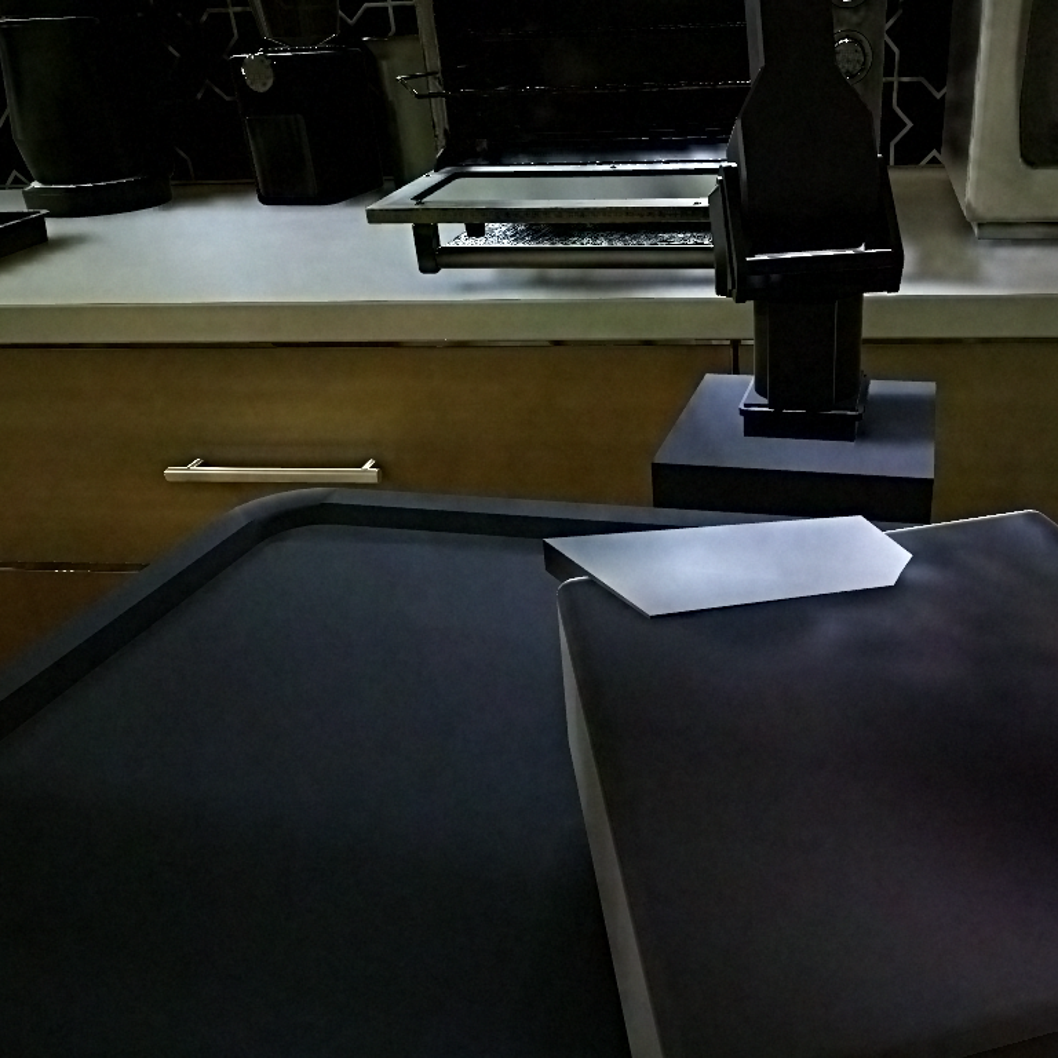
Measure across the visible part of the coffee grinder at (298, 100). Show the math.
Physical size ≈ 16.4 cm
Edge pixels: (238, 110), (369, 89)
Size in pixels = √((369 − 238)² + (110 − 89)²) = 133 px
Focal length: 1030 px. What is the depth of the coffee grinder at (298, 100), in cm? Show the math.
Depth = focal length × physical size ÷ size in pixels = 1030 × 16.4 ÷ 133 = 127.0 cm
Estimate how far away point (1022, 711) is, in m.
0.170
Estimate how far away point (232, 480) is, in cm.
88.9
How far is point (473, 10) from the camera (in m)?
1.038
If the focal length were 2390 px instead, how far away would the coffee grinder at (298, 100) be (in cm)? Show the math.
Depth = focal length × physical size ÷ size in pixels = 2390 × 16.4 ÷ 133 = 294.7 cm
